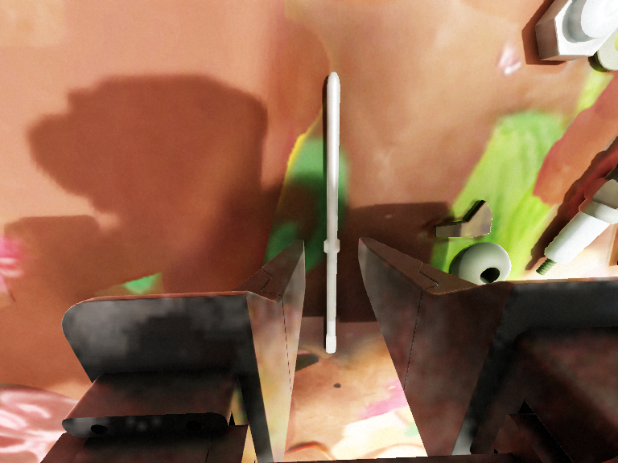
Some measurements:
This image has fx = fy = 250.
The spot at (x=80, y=396) - right of the hand or not? (Y/N)
Answer: N
How much lateral travel brings the tool tip in line with the spot at (x=51, y=354) in cm?
Answer: left by 15.6 cm
left/right + up/down from the gripper axis to the spot at (x=46, y=351)
Answer in cm.
Answer: left by 15.8 cm / down by 6.6 cm
how far do I still have to push forward to be even with the spot at (x=80, y=396)
Answer in cm.
Answer: approximately 0.5 cm
